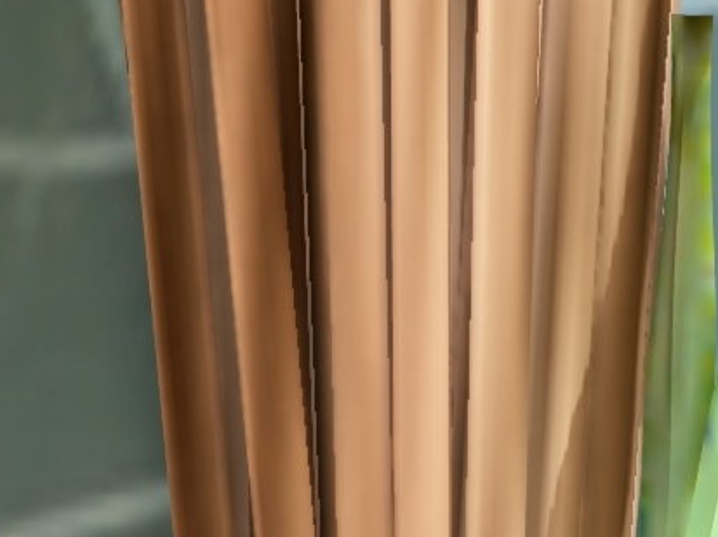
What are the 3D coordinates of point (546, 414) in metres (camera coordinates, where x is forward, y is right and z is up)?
(0.175, 0.015, -0.012)

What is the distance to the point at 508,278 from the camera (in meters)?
0.171

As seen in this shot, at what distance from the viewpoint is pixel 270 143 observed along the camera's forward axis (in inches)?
6.73

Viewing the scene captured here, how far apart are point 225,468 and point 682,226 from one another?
4.4cm

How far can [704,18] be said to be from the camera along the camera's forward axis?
170 millimetres

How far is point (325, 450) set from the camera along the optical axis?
0.178 metres

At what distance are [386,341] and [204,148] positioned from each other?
0.087ft

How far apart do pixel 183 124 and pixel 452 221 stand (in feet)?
0.080

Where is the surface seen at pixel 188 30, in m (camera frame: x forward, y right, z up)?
(0.187, -0.015, 0.021)

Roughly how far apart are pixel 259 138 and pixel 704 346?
0.131 ft

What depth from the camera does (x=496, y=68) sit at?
169 millimetres

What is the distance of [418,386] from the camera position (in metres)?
0.172

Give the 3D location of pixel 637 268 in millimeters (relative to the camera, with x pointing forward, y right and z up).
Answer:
(175, 23, 0)

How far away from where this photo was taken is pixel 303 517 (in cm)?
17.5

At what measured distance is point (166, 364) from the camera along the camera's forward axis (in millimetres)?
182

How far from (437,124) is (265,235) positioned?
0.016 metres

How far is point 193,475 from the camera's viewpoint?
7.21 inches
